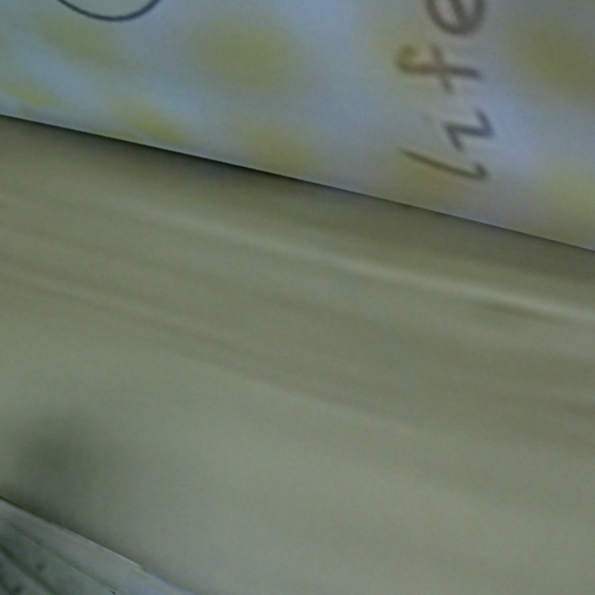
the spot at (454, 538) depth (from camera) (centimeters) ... 22.6
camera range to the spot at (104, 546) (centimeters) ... 22.8
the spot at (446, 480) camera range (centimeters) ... 23.5
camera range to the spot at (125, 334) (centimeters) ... 26.7
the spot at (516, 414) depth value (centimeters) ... 24.6
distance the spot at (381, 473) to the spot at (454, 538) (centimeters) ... 2.4
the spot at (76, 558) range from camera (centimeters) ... 22.2
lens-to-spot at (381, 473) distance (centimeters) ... 23.7
